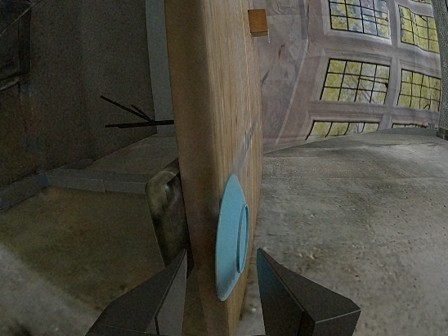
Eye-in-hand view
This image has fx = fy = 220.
Compute the x-y correction (tool frame, no approach) needed to point the gripper at the orange brown block. right 0.099 m / up 0.350 m
Compute the lateral displacement of the spot at (x=192, y=260) from the center of the fingertips. left 0.021 m
How far apart sideways are the gripper tips and the spot at (x=113, y=265), and in what direction? left 0.194 m
how far do I still have to push forward to be even with the orange brown block 0.259 m
tcp to the spot at (x=67, y=317) along the approach axis, how far 0.103 m
what's the forward distance to the spot at (x=192, y=260) from the fingertips along the approach axis 0.024 m
